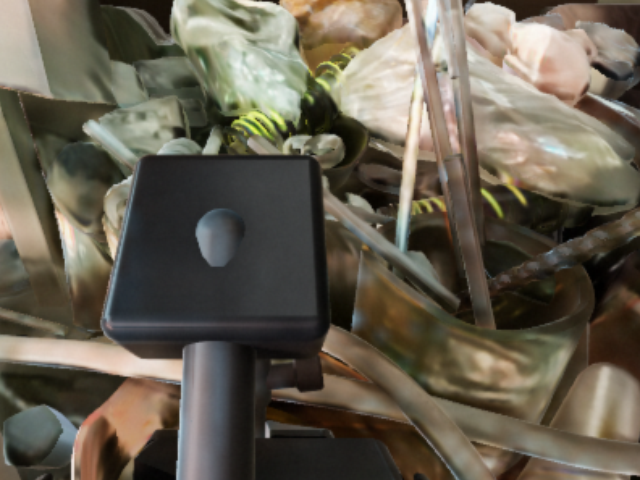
What is the depth value of the twisted rod at pixel (639, 225)? Answer in a sentence.

The twisted rod at pixel (639, 225) appears at a camera distance of 8.4 inches.

Measure the width of the crumpled plastic bag at pixel (222, 26) from the image. Answer in a sentence.

The width of the crumpled plastic bag at pixel (222, 26) is about 4.9 inches.

